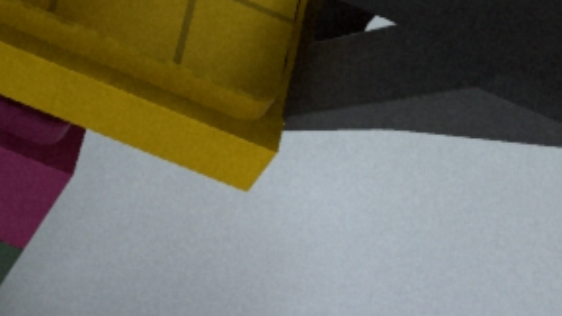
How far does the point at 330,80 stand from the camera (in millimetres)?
326

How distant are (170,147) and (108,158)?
3.66 inches

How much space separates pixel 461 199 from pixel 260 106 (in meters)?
0.125

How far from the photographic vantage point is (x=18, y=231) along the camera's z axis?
0.367 metres

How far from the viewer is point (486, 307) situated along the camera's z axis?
446 millimetres

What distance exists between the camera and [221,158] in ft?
1.115

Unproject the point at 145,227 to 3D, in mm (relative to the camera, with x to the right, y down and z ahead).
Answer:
(-21, 10, 428)

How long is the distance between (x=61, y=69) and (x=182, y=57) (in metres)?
0.014

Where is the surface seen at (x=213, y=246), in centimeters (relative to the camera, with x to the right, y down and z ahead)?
(-1.0, 1.4, 43.1)

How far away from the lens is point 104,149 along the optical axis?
1.419ft

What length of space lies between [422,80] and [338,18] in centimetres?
4.9

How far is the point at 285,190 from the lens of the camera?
44.2 cm

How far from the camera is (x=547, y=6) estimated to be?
0.887 ft

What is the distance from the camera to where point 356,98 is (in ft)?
1.031

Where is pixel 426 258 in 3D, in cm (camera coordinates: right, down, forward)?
(2.3, 1.6, 44.7)

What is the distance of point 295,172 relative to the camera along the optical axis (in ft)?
1.460
